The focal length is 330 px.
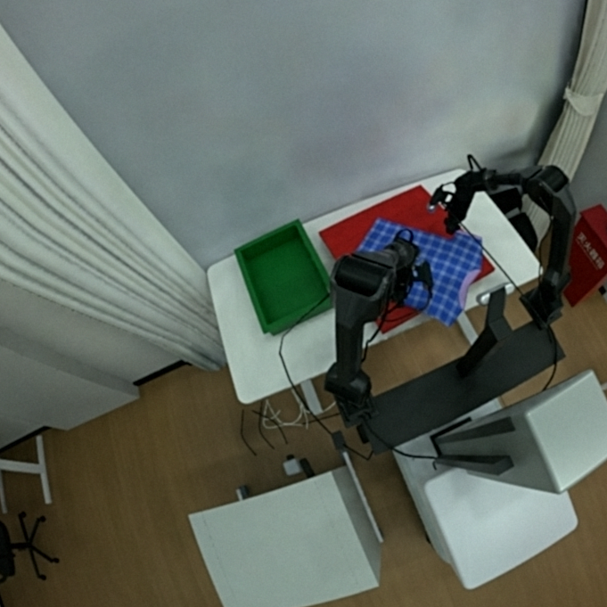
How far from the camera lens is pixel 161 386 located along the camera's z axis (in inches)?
79.45

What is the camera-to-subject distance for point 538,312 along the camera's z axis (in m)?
0.774

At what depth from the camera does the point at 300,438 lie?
1685mm

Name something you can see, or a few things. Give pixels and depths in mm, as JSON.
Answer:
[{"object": "red box lid", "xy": [603, 218], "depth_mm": 1202}, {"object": "white furniture", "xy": [265, 540], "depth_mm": 956}]

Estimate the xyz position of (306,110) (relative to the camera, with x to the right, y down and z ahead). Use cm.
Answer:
(-0.2, -59.1, 91.2)

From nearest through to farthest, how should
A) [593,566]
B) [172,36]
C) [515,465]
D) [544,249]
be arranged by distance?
[515,465]
[172,36]
[593,566]
[544,249]

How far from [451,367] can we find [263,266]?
78.1 cm

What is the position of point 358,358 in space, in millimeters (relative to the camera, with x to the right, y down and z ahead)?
(106, 106, 630)

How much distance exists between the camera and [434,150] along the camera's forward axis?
46.84 inches

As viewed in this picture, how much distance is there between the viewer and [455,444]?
87.1cm

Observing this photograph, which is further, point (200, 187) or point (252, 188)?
point (252, 188)

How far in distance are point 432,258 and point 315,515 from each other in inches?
37.43

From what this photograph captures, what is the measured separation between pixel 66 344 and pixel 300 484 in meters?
1.352

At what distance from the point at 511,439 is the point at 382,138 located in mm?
1042

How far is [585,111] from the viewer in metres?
0.909

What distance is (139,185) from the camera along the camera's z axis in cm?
93.1

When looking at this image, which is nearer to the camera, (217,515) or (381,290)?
(381,290)

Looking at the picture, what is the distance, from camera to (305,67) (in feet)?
2.564
